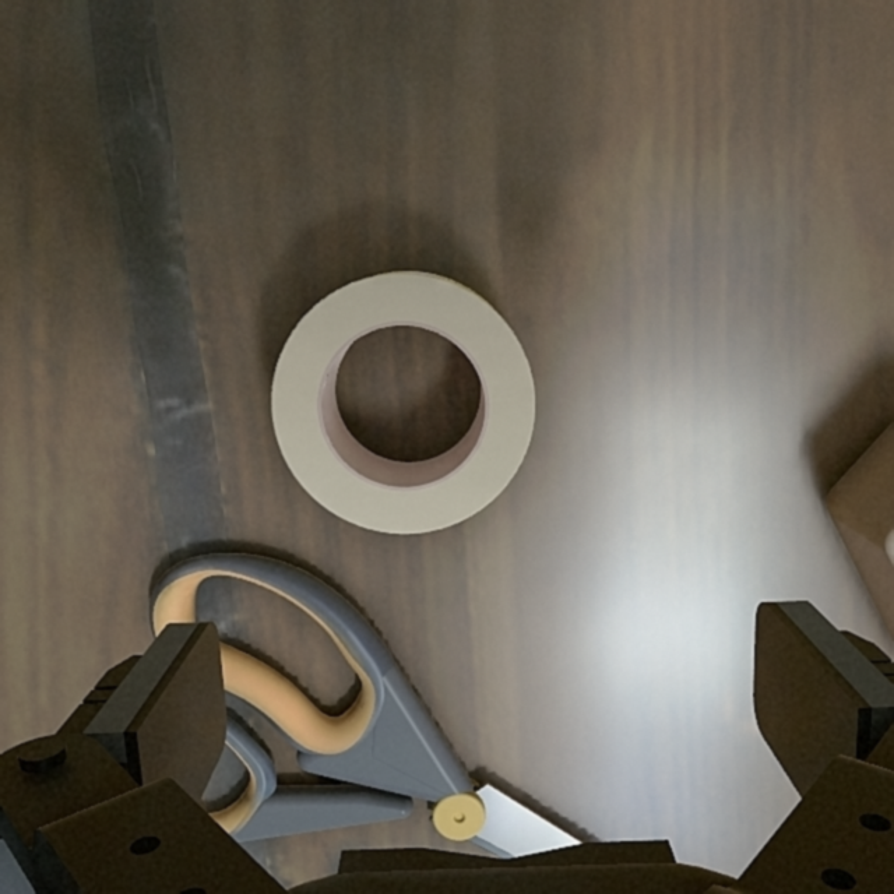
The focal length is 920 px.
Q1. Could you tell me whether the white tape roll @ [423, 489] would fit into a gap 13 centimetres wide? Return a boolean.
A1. True

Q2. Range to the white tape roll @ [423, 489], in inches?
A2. 8.8 inches.

